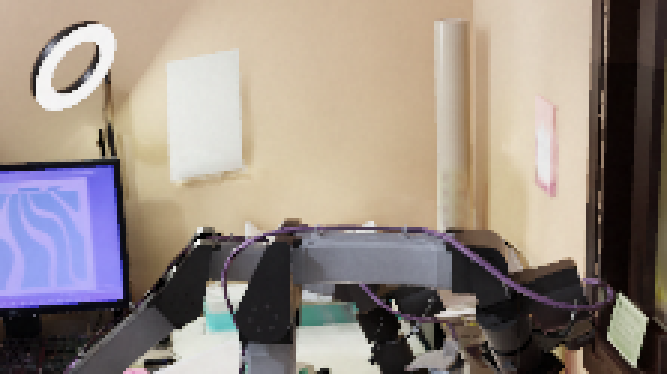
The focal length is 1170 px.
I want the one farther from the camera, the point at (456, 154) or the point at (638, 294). the point at (456, 154)
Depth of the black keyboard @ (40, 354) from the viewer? about 2.22 metres
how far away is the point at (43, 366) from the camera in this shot about 2.17 metres
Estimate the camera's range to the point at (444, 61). about 2.28 metres
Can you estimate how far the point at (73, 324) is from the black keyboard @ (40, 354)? about 0.18 metres
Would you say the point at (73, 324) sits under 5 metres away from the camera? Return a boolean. true
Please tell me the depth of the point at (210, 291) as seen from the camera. about 2.40 metres
